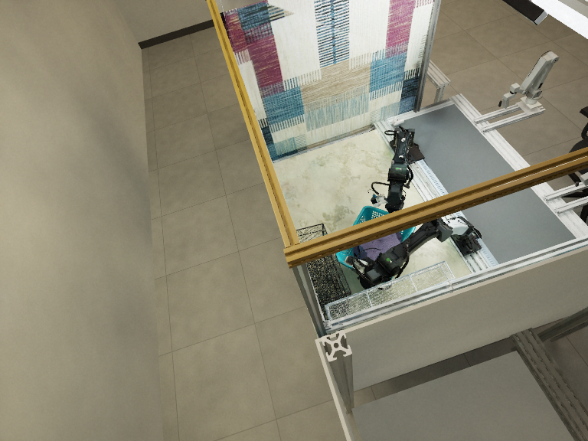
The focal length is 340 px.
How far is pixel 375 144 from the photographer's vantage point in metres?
2.037

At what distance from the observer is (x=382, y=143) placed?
203.2 centimetres

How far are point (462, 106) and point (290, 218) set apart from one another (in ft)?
6.270

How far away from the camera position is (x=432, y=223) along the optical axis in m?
1.270

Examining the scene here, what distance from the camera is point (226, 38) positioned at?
1.078 m

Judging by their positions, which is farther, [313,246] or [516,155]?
[516,155]

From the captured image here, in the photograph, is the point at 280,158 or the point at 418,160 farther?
the point at 280,158

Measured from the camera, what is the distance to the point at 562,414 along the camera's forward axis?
4.030 feet

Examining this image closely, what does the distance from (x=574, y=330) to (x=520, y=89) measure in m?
1.323

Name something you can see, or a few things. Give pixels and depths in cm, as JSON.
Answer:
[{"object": "white wire mesh basket", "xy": [396, 281], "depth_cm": 121.3}]

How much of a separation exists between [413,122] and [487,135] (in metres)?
0.418

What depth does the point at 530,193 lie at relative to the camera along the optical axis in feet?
5.580

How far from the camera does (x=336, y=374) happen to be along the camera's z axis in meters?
0.647

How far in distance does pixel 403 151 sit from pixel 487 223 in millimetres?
599

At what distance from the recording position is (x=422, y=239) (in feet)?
4.124

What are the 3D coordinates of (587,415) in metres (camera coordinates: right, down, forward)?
(1.055, 0.700, 1.206)

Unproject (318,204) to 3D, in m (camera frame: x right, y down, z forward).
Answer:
(0.138, -0.087, 1.862)

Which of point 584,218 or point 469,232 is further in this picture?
point 584,218
